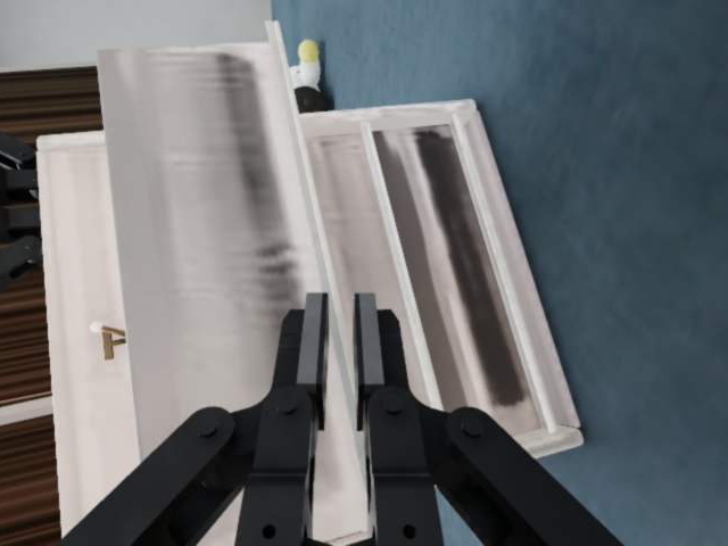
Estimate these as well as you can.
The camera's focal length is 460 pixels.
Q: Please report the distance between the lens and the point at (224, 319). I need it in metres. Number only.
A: 0.156
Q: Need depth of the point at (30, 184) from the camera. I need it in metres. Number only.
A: 0.274
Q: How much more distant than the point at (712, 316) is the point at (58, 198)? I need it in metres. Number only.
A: 0.046
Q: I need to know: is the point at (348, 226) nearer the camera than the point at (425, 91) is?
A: yes
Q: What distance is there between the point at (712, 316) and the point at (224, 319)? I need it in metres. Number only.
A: 0.175
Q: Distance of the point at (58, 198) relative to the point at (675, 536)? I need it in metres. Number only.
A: 0.321
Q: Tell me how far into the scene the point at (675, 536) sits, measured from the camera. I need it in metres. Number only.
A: 0.203
